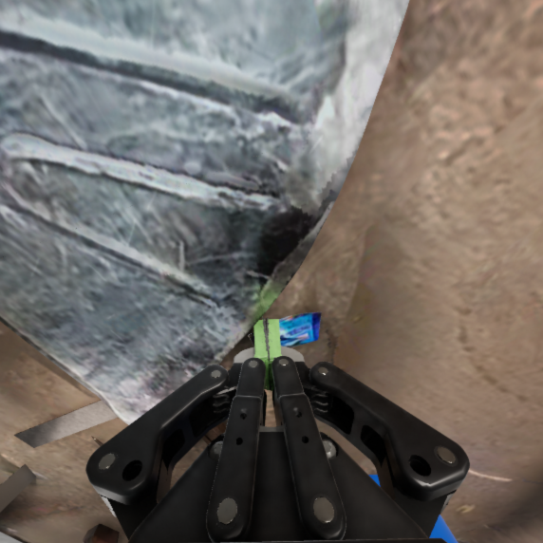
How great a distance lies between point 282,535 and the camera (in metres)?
0.056

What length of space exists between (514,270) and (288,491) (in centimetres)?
19.4

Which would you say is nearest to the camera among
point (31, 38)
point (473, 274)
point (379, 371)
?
point (31, 38)

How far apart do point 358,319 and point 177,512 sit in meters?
0.149

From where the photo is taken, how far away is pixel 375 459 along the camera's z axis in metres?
0.090

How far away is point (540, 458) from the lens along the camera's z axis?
0.806ft

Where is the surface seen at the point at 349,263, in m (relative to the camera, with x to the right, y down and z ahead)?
(0.050, -0.003, 0.157)

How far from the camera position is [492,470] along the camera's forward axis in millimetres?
253

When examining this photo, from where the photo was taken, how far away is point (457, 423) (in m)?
0.221

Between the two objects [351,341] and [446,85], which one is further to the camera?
[351,341]

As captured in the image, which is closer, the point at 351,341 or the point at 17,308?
the point at 17,308

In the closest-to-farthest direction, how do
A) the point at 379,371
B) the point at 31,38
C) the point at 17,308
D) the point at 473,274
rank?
the point at 31,38 → the point at 17,308 → the point at 473,274 → the point at 379,371

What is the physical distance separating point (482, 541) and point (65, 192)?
0.628 metres

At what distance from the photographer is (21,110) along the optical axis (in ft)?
0.294

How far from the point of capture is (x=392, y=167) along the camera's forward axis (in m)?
0.138

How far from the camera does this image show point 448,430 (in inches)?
8.85

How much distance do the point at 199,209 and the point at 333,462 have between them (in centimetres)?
11.7

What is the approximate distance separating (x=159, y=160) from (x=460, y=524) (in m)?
0.537

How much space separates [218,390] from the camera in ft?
0.324

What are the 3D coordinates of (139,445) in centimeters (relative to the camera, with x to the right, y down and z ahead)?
(-4.7, 6.2, 7.3)

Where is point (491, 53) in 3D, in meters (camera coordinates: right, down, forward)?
(0.100, -0.098, 0.123)

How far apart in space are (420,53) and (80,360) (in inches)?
10.26

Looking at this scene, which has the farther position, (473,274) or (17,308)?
(473,274)
